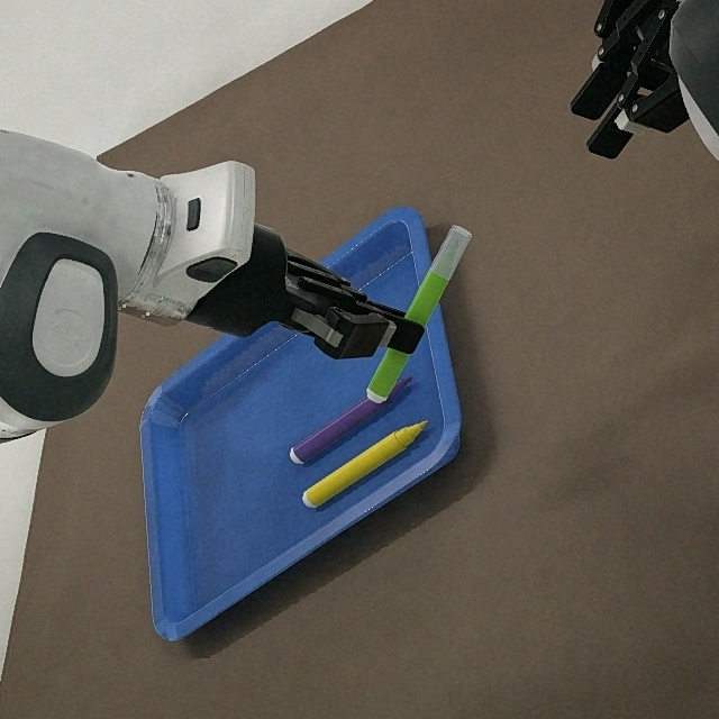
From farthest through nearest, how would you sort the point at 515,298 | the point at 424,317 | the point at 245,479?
the point at 245,479 → the point at 515,298 → the point at 424,317

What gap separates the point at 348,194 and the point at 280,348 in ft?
0.485

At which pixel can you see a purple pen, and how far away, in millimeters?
(320, 437), 1664 millimeters

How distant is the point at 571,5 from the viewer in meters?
1.707

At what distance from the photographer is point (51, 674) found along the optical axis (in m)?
1.804

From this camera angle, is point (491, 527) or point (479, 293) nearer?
point (491, 527)

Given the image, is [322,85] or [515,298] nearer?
[515,298]

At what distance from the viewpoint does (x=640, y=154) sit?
5.157 ft

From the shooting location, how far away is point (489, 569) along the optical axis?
149.4 cm

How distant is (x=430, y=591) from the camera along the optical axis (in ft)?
5.004

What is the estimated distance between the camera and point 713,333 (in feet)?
4.732

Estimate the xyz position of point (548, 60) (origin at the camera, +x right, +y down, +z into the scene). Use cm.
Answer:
(15.2, -24.1, 169.7)

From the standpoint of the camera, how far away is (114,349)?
49.47 inches

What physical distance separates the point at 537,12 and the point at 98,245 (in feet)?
1.952

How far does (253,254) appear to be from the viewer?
1.336 m

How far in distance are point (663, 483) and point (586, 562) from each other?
75 millimetres

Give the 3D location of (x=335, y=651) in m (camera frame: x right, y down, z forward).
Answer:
(-0.018, 0.217, 1.568)

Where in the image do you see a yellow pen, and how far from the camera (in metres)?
(352,469), 1.620 metres

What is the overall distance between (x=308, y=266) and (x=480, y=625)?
10.98 inches

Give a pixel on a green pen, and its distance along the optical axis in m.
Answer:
[381, 380], 1.447 m
